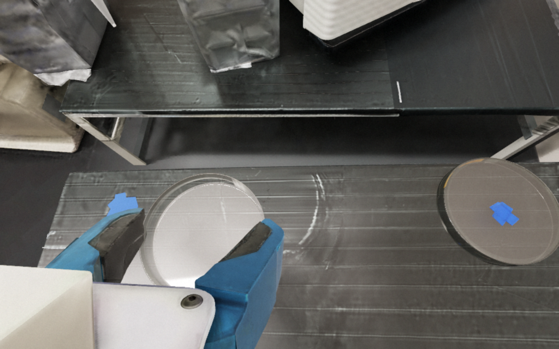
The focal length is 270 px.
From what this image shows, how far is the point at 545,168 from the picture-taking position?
247mm

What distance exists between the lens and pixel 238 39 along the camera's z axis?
28.4cm

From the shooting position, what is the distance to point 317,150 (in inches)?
17.37

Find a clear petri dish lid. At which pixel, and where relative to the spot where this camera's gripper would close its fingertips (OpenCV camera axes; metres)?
(524,217), offset (0.257, -0.004, 0.020)

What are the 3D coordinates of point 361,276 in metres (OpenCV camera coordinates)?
(0.068, 0.085, 0.221)

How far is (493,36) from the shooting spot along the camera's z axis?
0.313m

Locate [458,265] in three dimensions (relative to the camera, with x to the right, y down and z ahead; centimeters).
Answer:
(14.9, 7.5, 22.0)

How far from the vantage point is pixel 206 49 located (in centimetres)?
28.7

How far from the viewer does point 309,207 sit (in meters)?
0.246

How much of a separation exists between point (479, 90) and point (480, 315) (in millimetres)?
224

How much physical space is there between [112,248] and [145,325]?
0.074 metres

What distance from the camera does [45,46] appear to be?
0.290 meters

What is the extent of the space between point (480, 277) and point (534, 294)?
0.131ft

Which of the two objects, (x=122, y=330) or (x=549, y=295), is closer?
(x=122, y=330)

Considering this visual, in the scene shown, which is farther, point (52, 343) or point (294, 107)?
point (294, 107)

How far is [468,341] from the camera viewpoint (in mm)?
200

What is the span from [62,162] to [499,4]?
0.693m

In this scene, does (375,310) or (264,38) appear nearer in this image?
(375,310)
